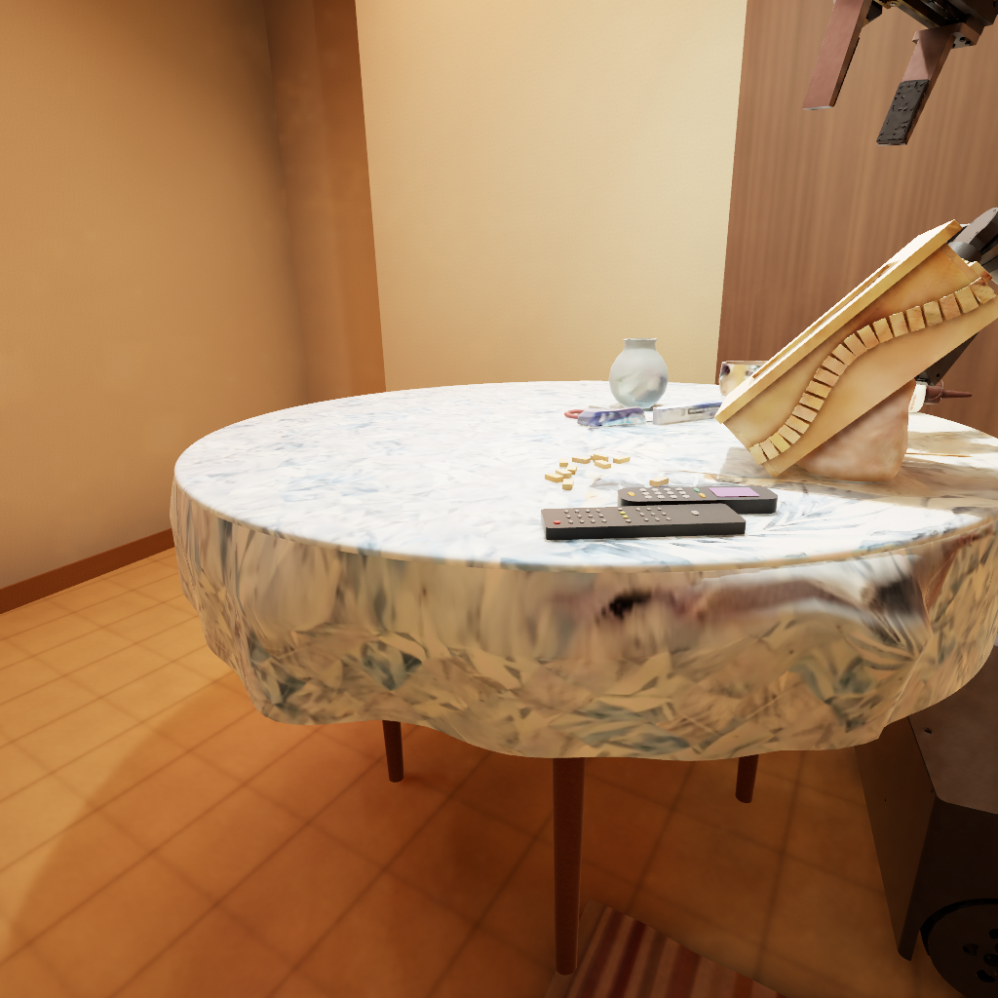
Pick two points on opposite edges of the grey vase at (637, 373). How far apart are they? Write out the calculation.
True size: about 9.9 cm
Edge pixels: (610, 373), (667, 373)
Apparent size = 667 - 610 = 57 px
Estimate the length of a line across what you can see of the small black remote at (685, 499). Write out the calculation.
True size: about 13.7 cm
Edge pixels: (617, 499), (777, 499)
Apparent size = 777 - 617 = 160 px
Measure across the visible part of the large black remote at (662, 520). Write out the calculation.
True size: about 16.3 cm
Edge pixels: (541, 524), (744, 518)
Apparent size = sqrt((744 - 541)^2 + (524 - 518)^2) = 203 px
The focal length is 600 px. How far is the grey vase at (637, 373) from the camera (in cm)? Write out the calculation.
Distance from the camera = focal length * true size / apparent size = 600 * 9.9 / 57 = 104.2 cm
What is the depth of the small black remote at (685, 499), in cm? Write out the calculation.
Distance from the camera = focal length * true size / apparent size = 600 * 13.7 / 160 = 51.4 cm
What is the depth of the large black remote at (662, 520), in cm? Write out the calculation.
Distance from the camera = focal length * true size / apparent size = 600 * 16.3 / 203 = 48.2 cm
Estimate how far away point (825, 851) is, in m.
1.048
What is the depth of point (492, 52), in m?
1.796
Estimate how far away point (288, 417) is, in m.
1.078
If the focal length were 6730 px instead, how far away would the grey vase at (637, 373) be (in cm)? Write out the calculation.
Distance from the camera = focal length * true size / apparent size = 6730 * 9.9 / 57 = 1168.9 cm
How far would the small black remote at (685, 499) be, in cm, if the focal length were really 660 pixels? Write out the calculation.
Distance from the camera = focal length * true size / apparent size = 660 * 13.7 / 160 = 56.5 cm
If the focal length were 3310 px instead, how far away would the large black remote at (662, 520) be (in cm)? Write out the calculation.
Distance from the camera = focal length * true size / apparent size = 3310 * 16.3 / 203 = 265.8 cm
